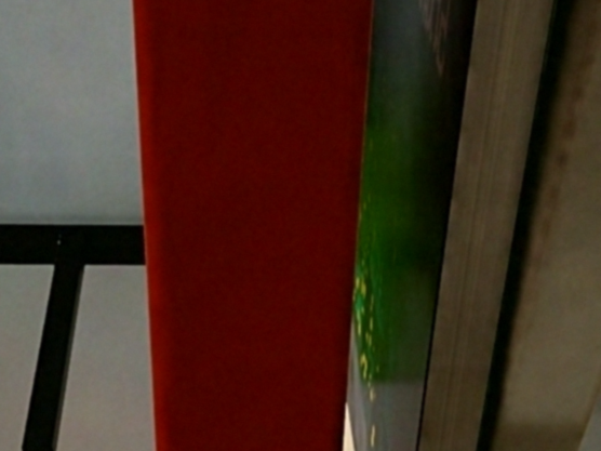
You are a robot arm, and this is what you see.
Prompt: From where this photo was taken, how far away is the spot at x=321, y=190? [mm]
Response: 115 mm, roughly.

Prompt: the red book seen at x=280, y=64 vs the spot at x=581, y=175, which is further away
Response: The spot at x=581, y=175 is further away.

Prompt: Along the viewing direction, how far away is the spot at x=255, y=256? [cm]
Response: Approximately 11.9 cm.

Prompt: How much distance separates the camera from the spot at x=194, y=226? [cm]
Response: 11.7 cm.

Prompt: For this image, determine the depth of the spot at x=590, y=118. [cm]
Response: 13.7 cm, roughly.

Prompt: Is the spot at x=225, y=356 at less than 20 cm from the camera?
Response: Yep

